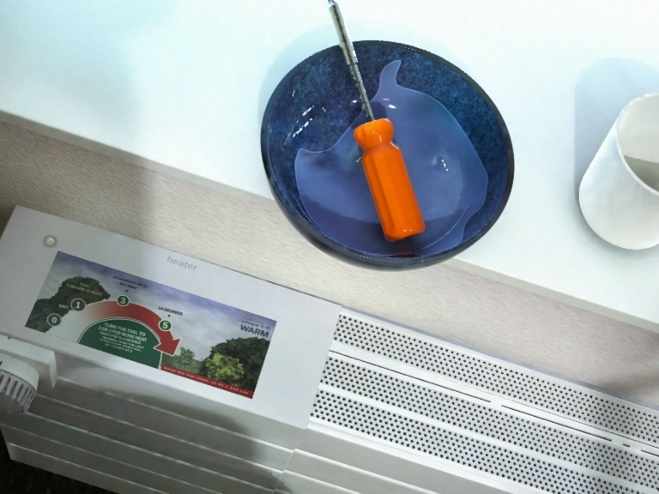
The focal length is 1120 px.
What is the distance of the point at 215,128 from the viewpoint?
85.8cm

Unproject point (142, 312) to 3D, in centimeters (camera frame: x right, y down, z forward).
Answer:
(-16.1, 5.6, 95.8)

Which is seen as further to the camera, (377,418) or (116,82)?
(377,418)

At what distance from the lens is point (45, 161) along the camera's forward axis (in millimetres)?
906

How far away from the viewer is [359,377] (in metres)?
0.97

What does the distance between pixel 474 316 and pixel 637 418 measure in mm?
186

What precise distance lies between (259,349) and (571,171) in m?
0.30

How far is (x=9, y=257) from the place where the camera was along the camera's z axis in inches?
37.84

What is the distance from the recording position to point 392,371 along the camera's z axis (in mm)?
975

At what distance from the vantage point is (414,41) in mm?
925

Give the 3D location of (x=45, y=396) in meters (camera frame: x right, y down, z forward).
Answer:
(-0.270, 0.143, 1.062)

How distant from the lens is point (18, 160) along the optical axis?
36.04 inches

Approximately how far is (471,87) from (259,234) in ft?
0.71

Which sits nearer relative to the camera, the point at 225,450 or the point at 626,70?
the point at 626,70

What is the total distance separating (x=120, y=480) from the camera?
1.26 m

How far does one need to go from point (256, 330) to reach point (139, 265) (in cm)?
11.8

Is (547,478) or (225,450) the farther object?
(225,450)
